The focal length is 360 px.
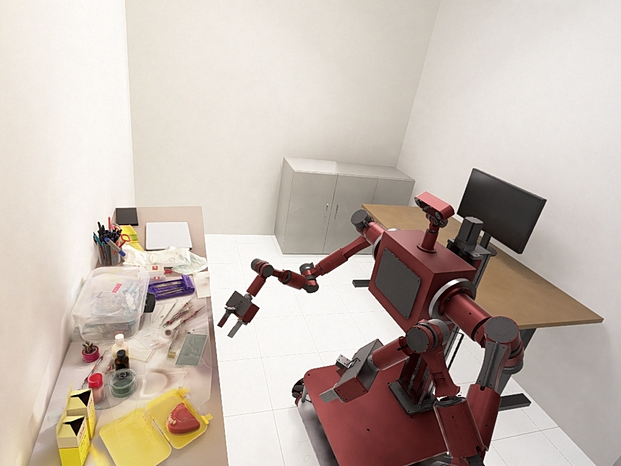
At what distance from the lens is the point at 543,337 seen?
7.264 ft

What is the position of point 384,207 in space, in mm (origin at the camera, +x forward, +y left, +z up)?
(2926, -606, 210)

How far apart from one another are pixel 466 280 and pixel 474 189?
1547 millimetres

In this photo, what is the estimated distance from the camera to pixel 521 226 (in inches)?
83.24

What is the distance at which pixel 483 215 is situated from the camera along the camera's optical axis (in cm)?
239.0

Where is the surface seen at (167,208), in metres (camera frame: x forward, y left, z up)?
(2.239, 0.892, 0.153)

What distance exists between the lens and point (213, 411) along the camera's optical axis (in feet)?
3.40

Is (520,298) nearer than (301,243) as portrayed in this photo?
Yes

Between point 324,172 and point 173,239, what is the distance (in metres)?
1.64

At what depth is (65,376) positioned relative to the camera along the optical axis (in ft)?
3.49

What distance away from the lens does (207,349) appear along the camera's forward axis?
1.25 m

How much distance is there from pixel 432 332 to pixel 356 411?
993mm

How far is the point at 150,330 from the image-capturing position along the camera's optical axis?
4.209ft

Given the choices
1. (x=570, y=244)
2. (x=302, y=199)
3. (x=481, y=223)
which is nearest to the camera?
(x=481, y=223)

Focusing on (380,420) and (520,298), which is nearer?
(380,420)

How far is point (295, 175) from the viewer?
3.05 m

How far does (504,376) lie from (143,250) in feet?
6.65
